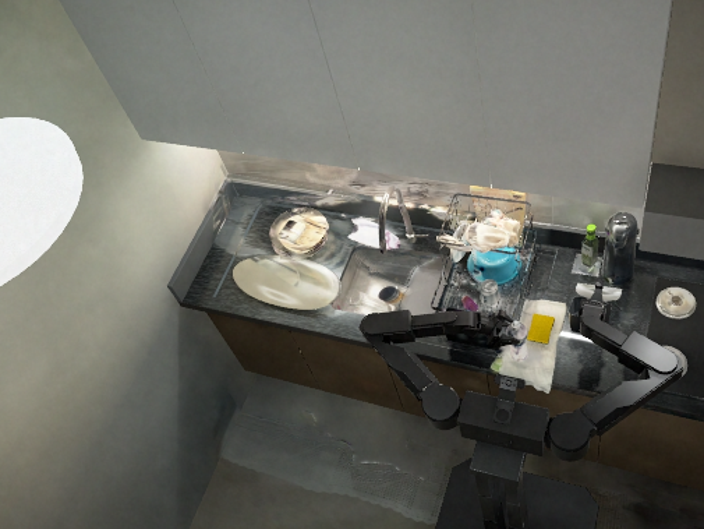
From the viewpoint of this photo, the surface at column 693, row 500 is 3.22m away.
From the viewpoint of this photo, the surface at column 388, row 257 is 3.27m away.
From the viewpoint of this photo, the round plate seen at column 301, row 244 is 3.23m away.
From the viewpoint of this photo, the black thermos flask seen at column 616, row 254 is 2.72m away.
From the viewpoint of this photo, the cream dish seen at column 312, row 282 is 3.14m away.
